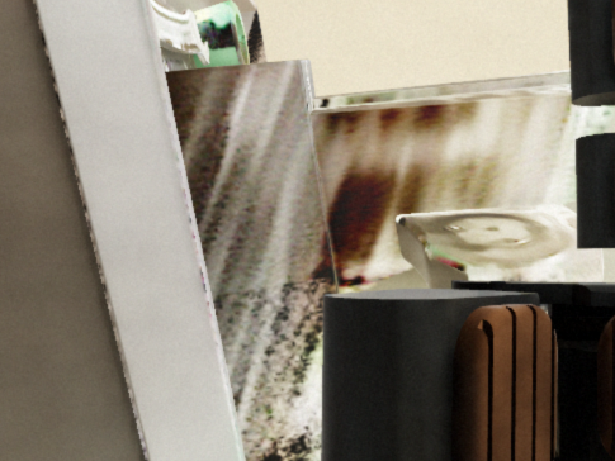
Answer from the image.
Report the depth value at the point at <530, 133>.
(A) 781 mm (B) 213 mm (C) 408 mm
(B)
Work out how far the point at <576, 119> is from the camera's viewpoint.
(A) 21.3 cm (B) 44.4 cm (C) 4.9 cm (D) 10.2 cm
(A)
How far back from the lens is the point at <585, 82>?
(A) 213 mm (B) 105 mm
(B)
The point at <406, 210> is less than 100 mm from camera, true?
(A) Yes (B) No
(B)
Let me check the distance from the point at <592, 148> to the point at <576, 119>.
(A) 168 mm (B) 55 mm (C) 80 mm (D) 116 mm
(D)
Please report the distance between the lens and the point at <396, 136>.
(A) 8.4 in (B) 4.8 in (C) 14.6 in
(A)
